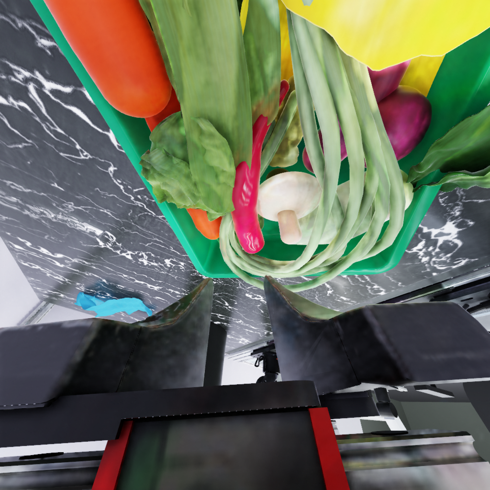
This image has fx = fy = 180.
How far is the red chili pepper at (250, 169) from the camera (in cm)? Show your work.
True size: about 12.3 cm
Endpoints: (246, 252), (253, 124)
Size in pixels = sqrt((253 - 246)^2 + (252 - 124)^2) = 128 px
Distance from the camera = focal length * true size / size in pixels = 180 * 12.3 / 128 = 17.3 cm
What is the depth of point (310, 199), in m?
0.17
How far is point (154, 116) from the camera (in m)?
0.13
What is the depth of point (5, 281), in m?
0.45
